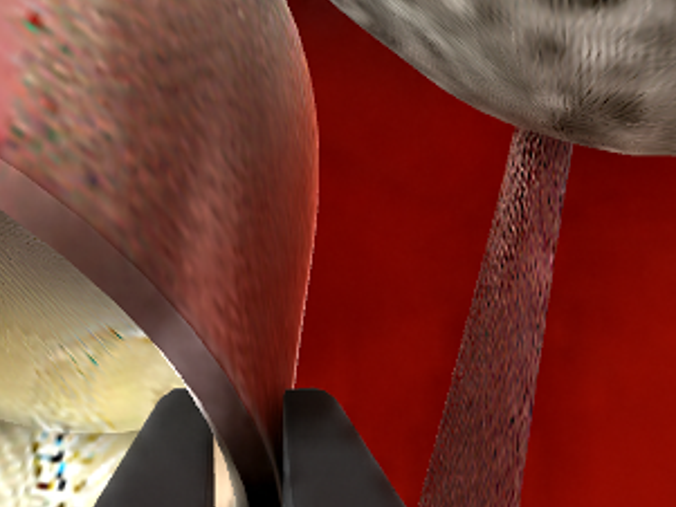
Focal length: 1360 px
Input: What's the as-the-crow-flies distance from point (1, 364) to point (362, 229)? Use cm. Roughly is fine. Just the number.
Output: 7
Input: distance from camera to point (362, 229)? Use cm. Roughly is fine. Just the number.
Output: 17
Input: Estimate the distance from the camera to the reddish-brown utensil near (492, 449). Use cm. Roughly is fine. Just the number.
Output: 11
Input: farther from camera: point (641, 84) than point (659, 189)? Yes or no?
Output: No.
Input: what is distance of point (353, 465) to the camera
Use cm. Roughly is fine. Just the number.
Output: 8
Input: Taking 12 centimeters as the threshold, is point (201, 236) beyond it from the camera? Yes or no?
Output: No.
